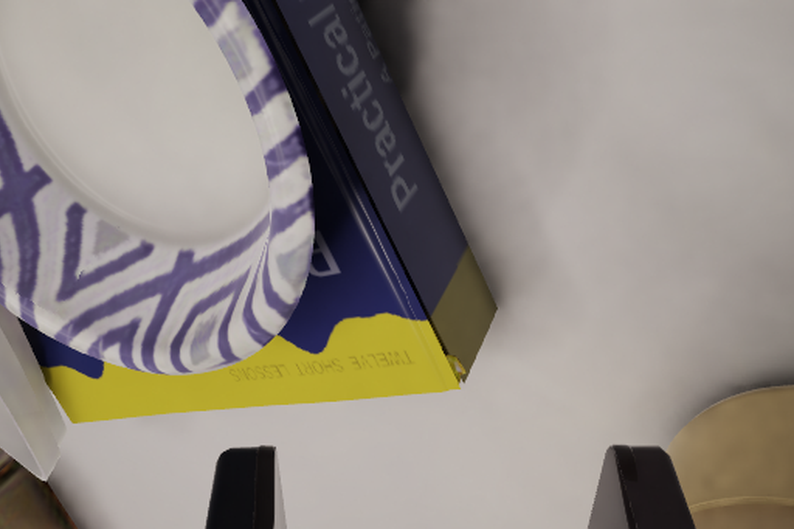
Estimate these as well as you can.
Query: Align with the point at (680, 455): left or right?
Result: right
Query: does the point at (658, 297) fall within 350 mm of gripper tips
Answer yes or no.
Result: yes
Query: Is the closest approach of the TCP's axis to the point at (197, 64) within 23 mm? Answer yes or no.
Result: no
